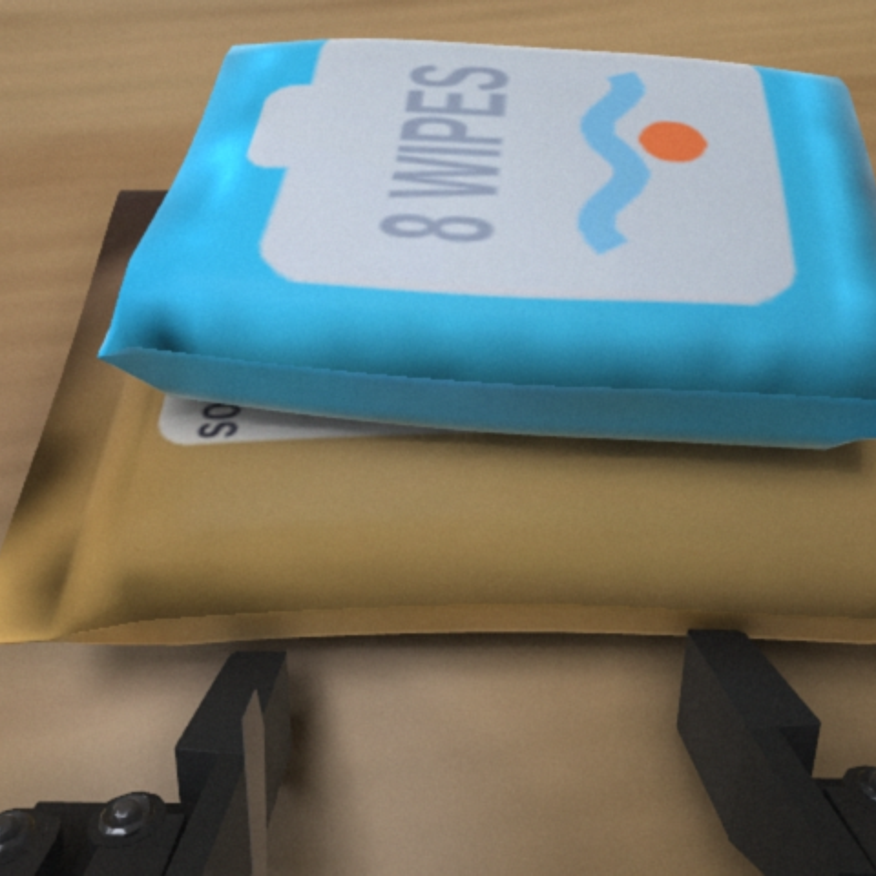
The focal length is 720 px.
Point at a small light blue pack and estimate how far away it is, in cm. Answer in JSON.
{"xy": [643, 256], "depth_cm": 6.9}
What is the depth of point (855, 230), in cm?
7.2
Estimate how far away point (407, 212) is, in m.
0.073
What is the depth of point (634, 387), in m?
0.070
